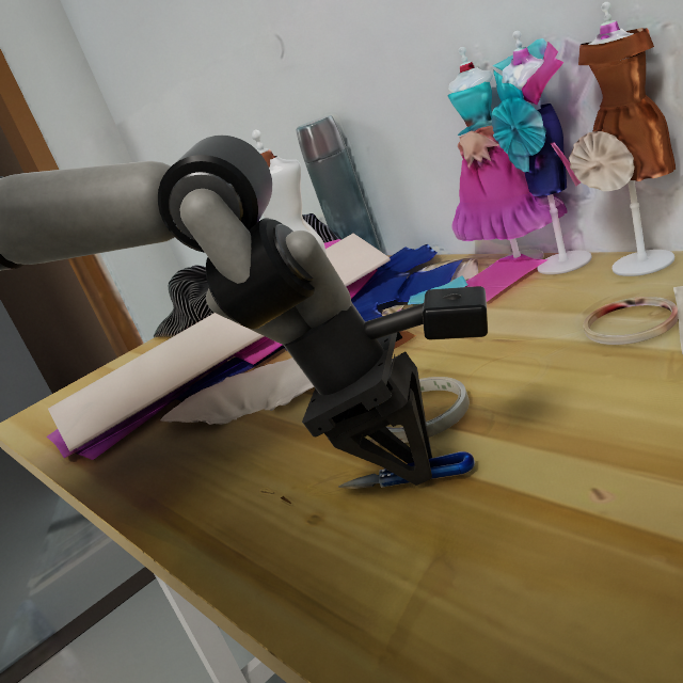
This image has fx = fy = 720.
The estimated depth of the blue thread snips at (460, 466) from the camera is 0.531 metres.
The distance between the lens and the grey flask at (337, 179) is 1.073 metres.
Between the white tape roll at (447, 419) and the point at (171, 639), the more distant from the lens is the point at (171, 639).
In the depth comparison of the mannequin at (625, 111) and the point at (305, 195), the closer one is the mannequin at (625, 111).
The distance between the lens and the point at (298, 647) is 0.437 metres.
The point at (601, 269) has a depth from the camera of 0.803 metres.
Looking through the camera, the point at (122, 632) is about 1.733 metres away.
